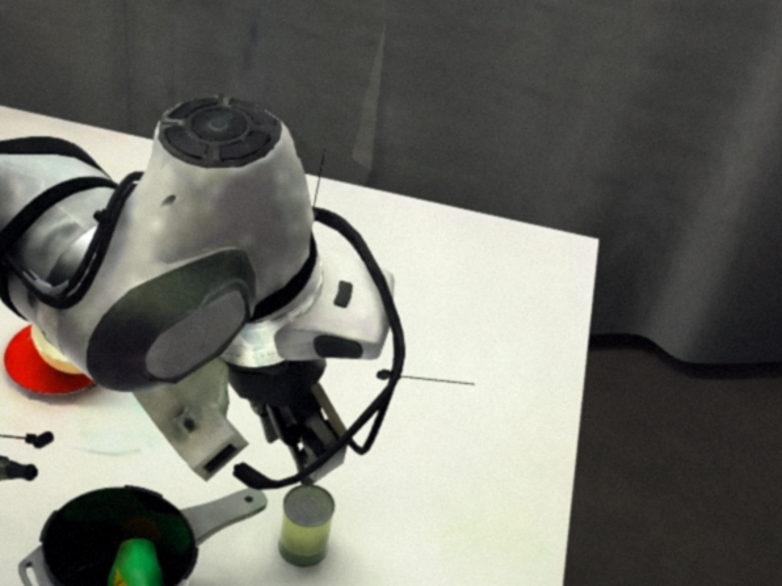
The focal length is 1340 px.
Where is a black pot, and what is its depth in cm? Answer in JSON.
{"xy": [68, 561], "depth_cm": 108.9}
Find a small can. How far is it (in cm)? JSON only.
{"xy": [301, 528], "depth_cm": 110.4}
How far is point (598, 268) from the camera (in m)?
2.29
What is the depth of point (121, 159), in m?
1.46
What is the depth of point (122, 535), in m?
1.10
